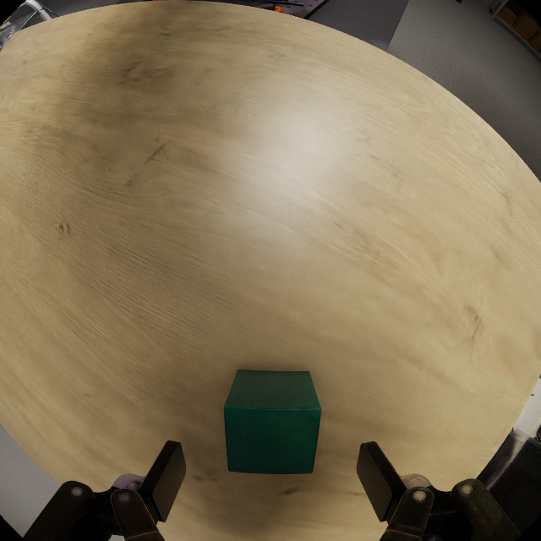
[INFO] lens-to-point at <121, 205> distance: 16.4 centimeters
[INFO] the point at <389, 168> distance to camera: 16.1 centimeters
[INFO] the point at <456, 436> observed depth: 16.1 centimeters
